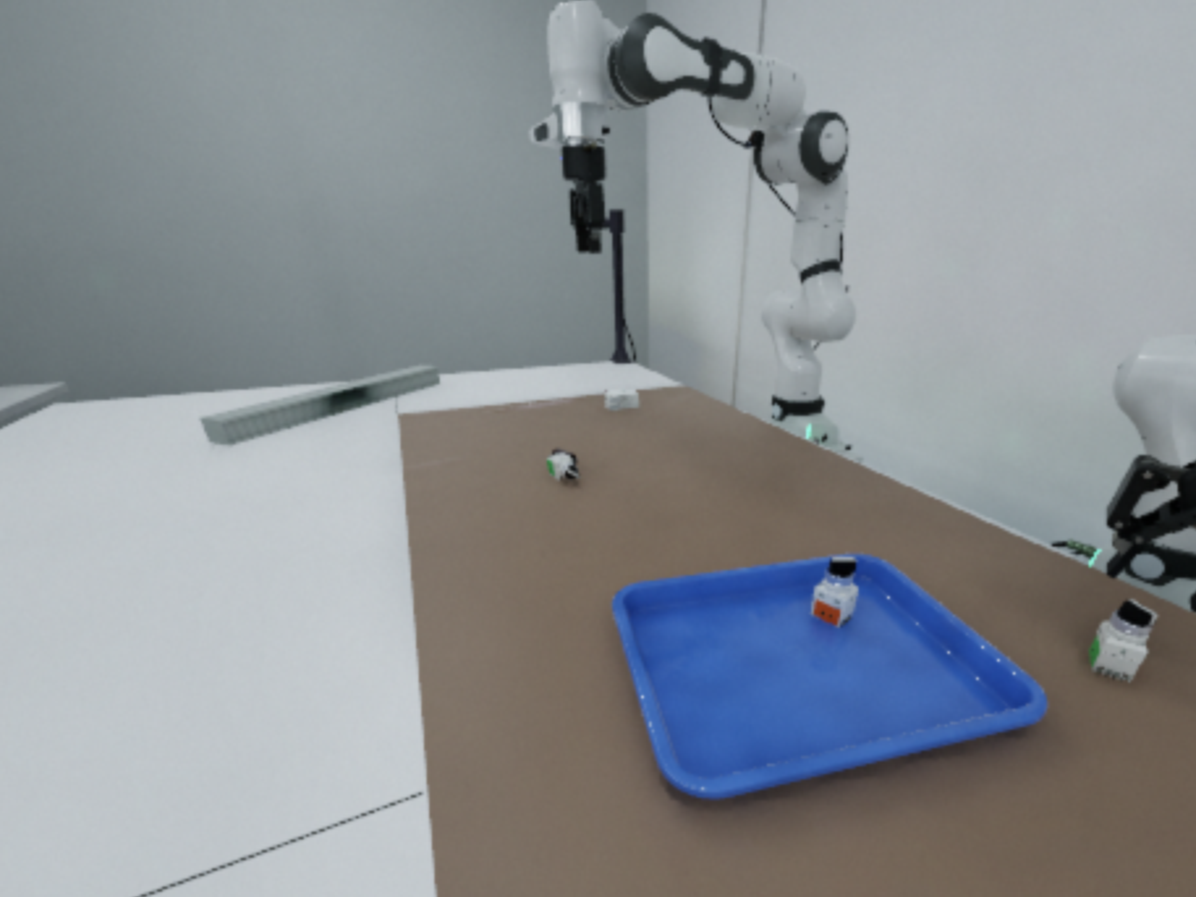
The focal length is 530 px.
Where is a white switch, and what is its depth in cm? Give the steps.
Location: (1129, 644)
Edge pixels: (1106, 676), (1138, 604)
Size in the image = sqrt((1138 - 1106)**2 + (676 - 604)**2) = 79 px
Physical size ~ 7.5 cm
Distance = focal length * physical size / size in the image = 530 * 7.5 / 79 = 50.3 cm
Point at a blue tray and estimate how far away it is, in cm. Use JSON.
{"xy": [880, 681], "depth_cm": 48.6}
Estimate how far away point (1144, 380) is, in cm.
65.6
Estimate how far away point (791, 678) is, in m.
0.489
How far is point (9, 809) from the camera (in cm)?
37.4
